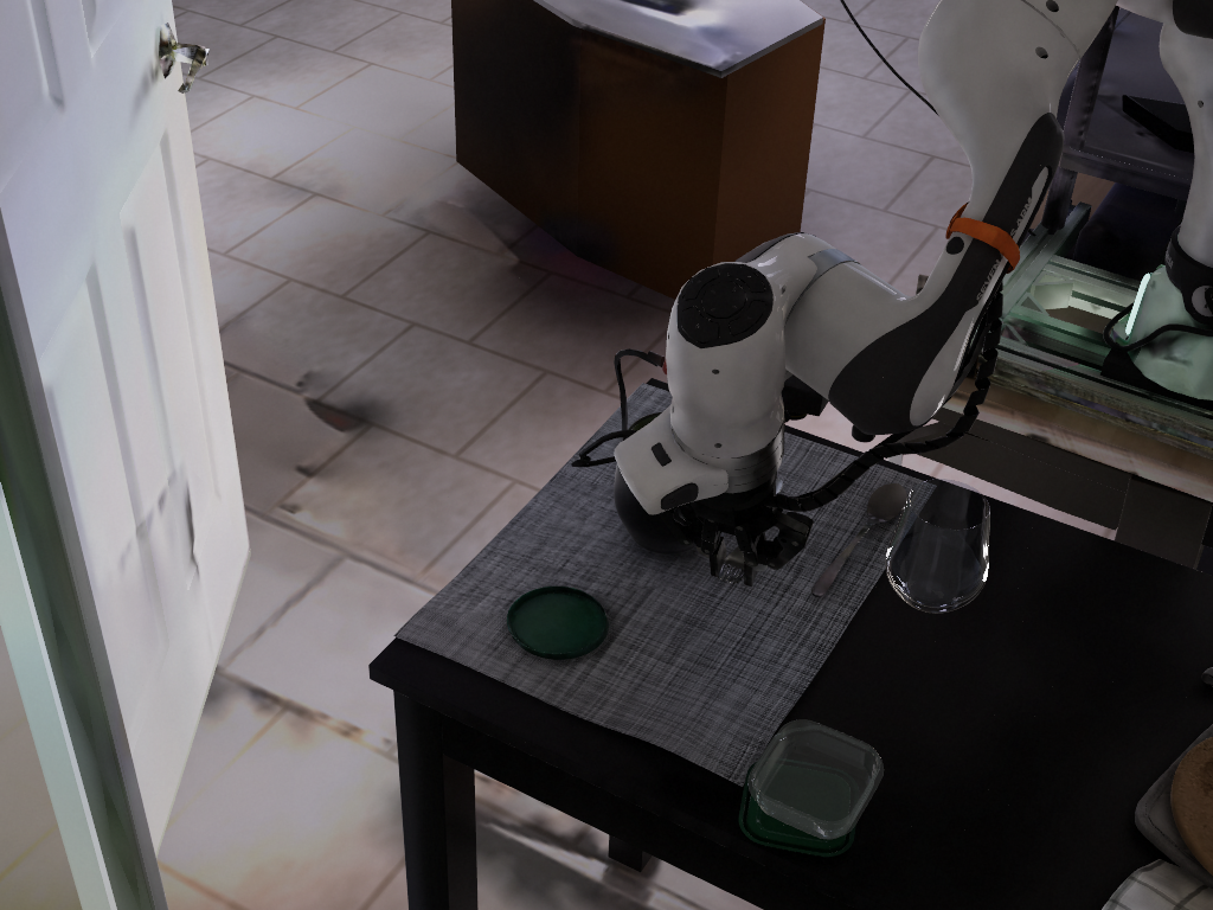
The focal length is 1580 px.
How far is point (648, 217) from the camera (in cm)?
313.0
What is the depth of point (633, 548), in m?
1.48
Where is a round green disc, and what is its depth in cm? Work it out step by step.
Position in the image: (565, 634)
Edges: (506, 623), (608, 623)
Size in the image = 608 − 506 = 102 px
Actual size ≈ 8.9 cm
Distance = focal length × actual size / size in the image = 1580 × 8.9 / 102 = 137.9 cm
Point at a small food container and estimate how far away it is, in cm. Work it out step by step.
Position in the image: (821, 774)
Edges: (763, 751), (868, 804)
Size in the image = √((868 − 763)² + (804 − 751)²) = 118 px
Actual size ≈ 9.0 cm
Distance = focal length × actual size / size in the image = 1580 × 9.0 / 118 = 120.5 cm
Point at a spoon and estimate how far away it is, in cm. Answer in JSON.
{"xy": [885, 507], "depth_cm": 152.7}
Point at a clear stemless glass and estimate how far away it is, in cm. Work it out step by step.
Position in the image: (930, 557)
Edges: (935, 613), (939, 478)
Size in the image = √((939 − 935)² + (613 − 478)²) = 135 px
Actual size ≈ 11.9 cm
Distance = focal length × actual size / size in the image = 1580 × 11.9 / 135 = 139.3 cm
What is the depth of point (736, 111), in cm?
291.3
